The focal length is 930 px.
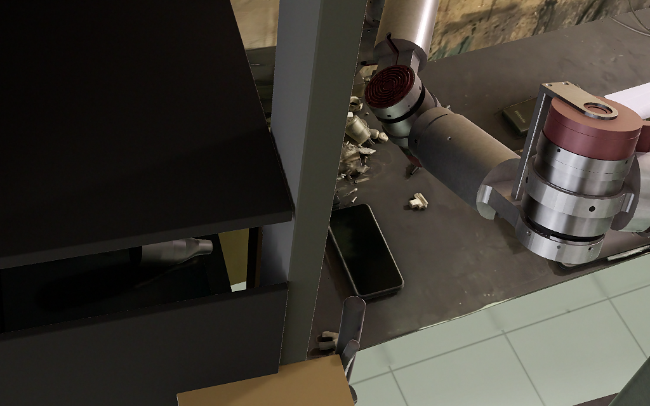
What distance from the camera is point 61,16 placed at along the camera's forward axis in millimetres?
1105

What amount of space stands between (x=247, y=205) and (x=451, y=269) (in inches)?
23.13

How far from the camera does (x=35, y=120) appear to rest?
1007 mm

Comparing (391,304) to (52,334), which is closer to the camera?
(52,334)

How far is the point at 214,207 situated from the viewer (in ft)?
3.155

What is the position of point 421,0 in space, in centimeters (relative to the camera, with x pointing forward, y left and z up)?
(122.7, -12.8, 26.7)

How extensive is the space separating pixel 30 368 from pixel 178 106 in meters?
0.346

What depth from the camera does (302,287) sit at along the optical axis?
1.103m

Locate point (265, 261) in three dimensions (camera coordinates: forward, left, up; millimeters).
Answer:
(1223, 78, -77)

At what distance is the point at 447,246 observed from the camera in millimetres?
1498

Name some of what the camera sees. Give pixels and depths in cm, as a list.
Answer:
- black smartphone (367, 271): 143.3 cm

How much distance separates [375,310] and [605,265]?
393 mm

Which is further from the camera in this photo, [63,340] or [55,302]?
[55,302]

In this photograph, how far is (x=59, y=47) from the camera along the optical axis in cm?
107.5

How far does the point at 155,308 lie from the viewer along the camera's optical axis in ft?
3.423

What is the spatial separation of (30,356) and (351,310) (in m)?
0.419

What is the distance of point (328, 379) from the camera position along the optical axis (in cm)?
125.3

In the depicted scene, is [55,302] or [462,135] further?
[55,302]
